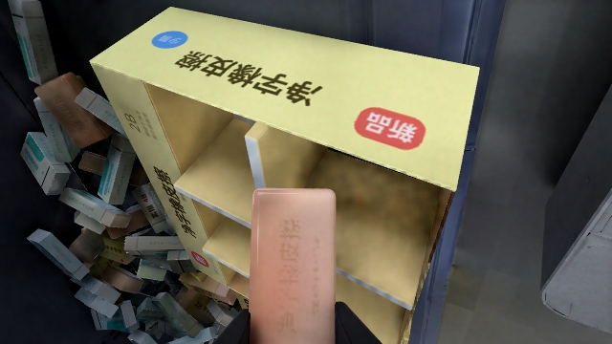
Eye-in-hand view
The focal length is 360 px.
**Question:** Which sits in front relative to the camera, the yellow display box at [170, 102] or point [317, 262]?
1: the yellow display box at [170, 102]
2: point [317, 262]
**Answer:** 2: point [317, 262]

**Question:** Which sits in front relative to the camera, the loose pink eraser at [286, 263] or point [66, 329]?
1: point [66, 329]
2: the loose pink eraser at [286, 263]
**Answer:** 2: the loose pink eraser at [286, 263]

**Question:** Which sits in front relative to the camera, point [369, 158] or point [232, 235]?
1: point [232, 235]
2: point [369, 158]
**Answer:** 2: point [369, 158]

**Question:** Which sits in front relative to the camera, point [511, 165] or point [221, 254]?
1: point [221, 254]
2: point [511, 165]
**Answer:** 1: point [221, 254]

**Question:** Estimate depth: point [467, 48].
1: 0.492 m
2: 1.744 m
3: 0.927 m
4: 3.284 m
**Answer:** 1: 0.492 m

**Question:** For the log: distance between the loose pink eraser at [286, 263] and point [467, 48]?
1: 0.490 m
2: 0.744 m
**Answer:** 1: 0.490 m

